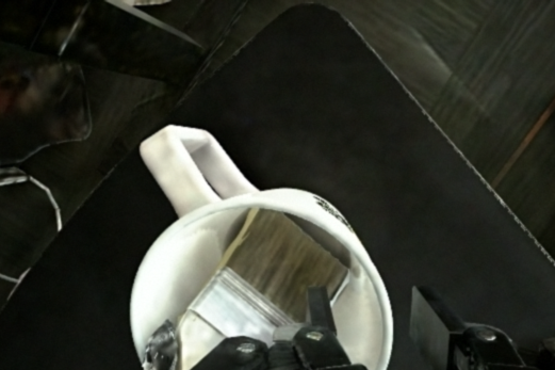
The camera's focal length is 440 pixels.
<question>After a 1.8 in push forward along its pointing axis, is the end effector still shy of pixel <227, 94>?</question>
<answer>Yes</answer>
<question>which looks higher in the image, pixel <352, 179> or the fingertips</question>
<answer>Pixel <352, 179></answer>
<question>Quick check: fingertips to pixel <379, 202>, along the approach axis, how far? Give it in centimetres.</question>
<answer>7.0 cm</answer>
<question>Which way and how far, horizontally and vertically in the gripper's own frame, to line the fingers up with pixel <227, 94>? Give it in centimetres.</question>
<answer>Left by 6.1 cm / up by 8.2 cm</answer>
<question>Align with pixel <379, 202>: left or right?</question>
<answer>Right</answer>
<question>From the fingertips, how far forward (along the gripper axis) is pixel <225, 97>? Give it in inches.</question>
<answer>3.2 in</answer>
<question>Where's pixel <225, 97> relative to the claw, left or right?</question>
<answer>Left</answer>
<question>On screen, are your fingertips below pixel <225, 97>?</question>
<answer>Yes</answer>
